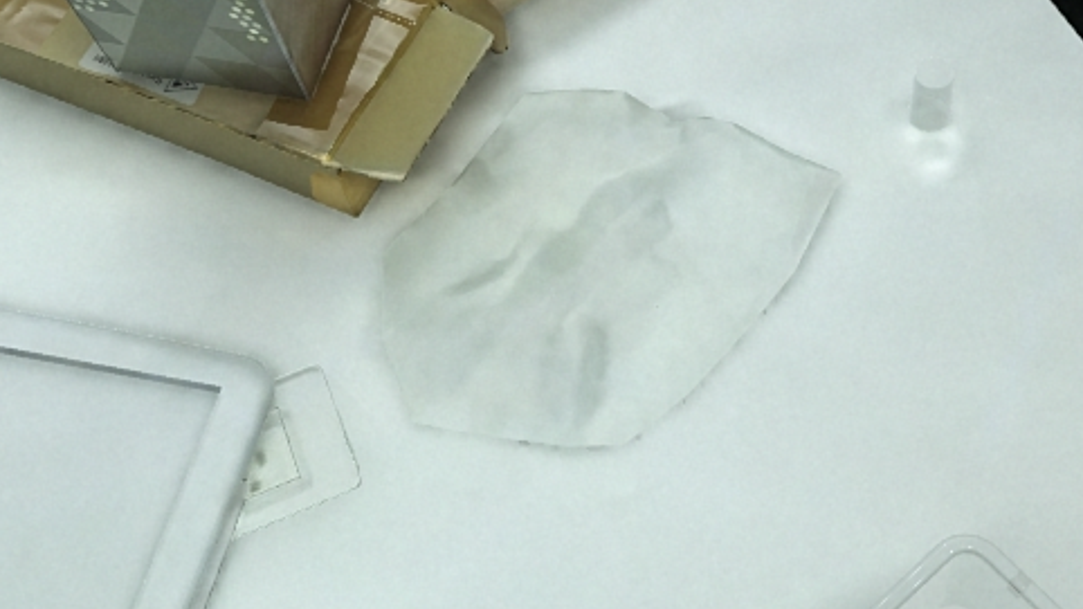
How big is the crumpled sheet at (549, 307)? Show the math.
Physical size ≈ 22.6 cm
Endpoints: (442, 427), (719, 119)
Size in the image = √((719 − 442)² + (427 − 119)²) = 414 px
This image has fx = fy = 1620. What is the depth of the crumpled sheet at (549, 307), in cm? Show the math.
Distance from the camera = focal length × physical size / size in the image = 1620 × 22.6 / 414 = 88.4 cm
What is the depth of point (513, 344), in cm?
82.8
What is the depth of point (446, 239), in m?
0.866
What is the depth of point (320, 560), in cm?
77.3
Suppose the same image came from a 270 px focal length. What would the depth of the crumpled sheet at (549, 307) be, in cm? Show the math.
Distance from the camera = focal length × physical size / size in the image = 270 × 22.6 / 414 = 14.7 cm
